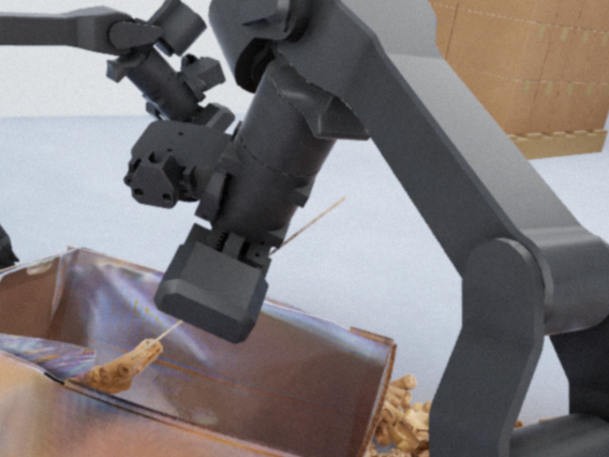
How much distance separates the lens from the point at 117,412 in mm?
530

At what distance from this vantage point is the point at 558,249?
24.1cm

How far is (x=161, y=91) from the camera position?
37.90 inches

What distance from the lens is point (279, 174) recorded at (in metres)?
0.410

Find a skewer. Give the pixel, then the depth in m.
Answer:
[113,377], 0.612 m

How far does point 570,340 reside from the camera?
278mm

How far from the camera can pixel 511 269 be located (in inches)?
9.44

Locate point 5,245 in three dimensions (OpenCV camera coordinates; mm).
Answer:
(-395, 22, 907)

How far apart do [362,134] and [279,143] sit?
50mm

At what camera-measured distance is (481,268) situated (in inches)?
9.93

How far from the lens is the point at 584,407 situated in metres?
0.288

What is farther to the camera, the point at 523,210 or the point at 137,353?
the point at 137,353

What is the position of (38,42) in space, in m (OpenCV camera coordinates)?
(-0.330, -0.231, 0.847)

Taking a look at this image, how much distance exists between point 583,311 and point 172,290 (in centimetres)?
23.5

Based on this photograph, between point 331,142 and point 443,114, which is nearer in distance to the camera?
point 443,114

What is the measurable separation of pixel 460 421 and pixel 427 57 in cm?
16.7

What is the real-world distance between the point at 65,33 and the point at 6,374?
0.482m

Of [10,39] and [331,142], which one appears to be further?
[10,39]
